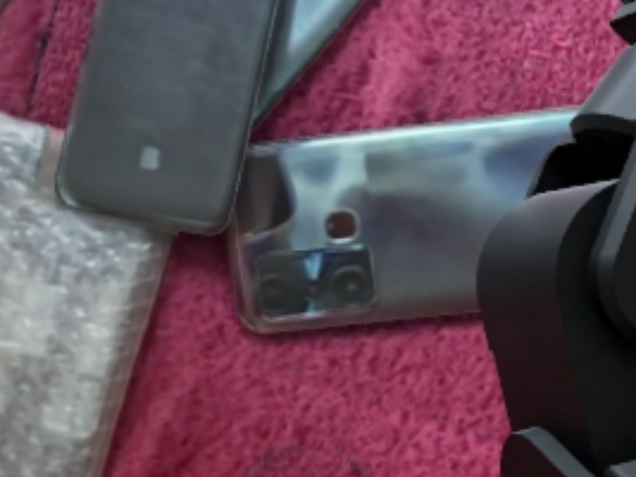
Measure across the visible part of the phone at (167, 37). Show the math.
Real size ≈ 7.1 cm
Edges: (90, 20), (265, 59)
Apparent size = √((265 - 90)² + (59 - 20)²) = 179 px
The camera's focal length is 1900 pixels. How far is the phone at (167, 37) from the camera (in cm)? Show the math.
Distance from the camera = focal length × real size / apparent size = 1900 × 7.1 / 179 = 75.4 cm
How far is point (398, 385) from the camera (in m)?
0.726
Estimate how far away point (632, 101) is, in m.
0.534
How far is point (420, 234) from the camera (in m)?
0.730
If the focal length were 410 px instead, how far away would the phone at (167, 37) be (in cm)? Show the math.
Distance from the camera = focal length × real size / apparent size = 410 × 7.1 / 179 = 16.3 cm
